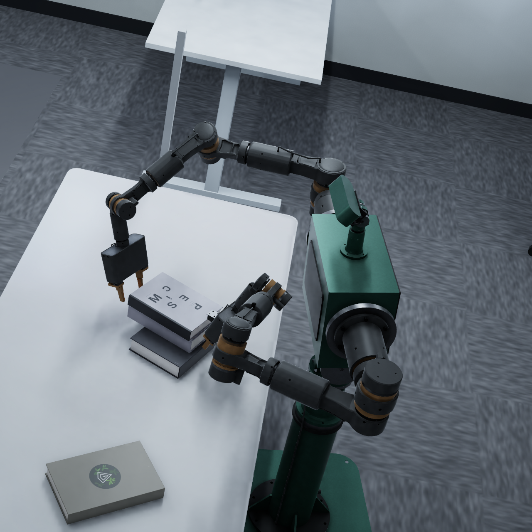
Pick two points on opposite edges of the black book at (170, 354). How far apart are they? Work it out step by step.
Physical span ~ 19.2 cm
Edge pixels: (130, 346), (198, 360)
Span in the image = sqrt((198 - 130)**2 + (360 - 346)**2) = 69 px
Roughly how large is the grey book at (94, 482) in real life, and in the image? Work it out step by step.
Physical span ~ 24.4 cm
Edge pixels: (54, 494), (153, 467)
Span in the image = sqrt((153 - 54)**2 + (494 - 467)**2) = 103 px
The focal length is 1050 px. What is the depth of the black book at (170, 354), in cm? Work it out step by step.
Depth = focal length * physical span / span in the image = 1050 * 19.2 / 69 = 292.2 cm
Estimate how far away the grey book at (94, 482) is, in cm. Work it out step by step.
Depth = focal length * physical span / span in the image = 1050 * 24.4 / 103 = 248.7 cm
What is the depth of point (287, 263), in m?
3.368
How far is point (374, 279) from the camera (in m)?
2.483
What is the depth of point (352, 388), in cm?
401.9
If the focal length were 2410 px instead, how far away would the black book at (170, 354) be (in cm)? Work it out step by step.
Depth = focal length * physical span / span in the image = 2410 * 19.2 / 69 = 670.6 cm
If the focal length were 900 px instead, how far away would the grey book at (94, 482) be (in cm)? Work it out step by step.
Depth = focal length * physical span / span in the image = 900 * 24.4 / 103 = 213.2 cm
